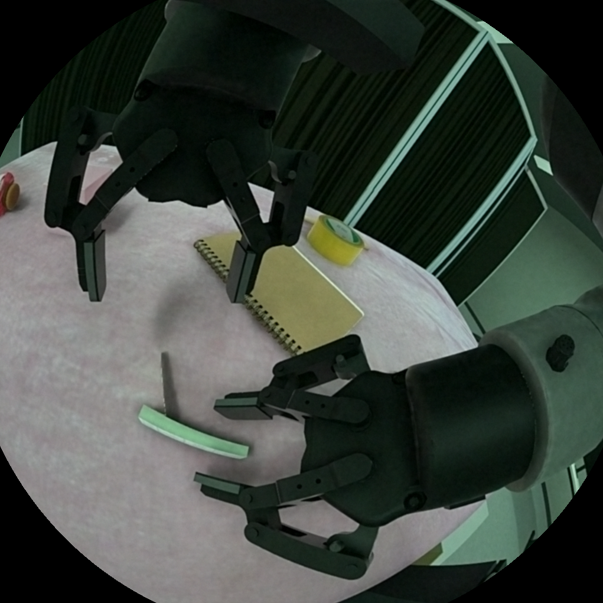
### Quick one: depth of the yellow tape roll near (322, 239)?
[A] 24.3 cm
[B] 40.0 cm
B

### How far would I have to move to get from the yellow tape roll near (322, 239) to the pale green bar near (172, 428) in a straight line?
[A] 36.3 cm
[B] 51.4 cm
A

### Depth estimate for the point at (512, 367), please.
[A] 11.0 cm
[B] 1.8 cm
[C] 6.0 cm
[D] 3.3 cm
C

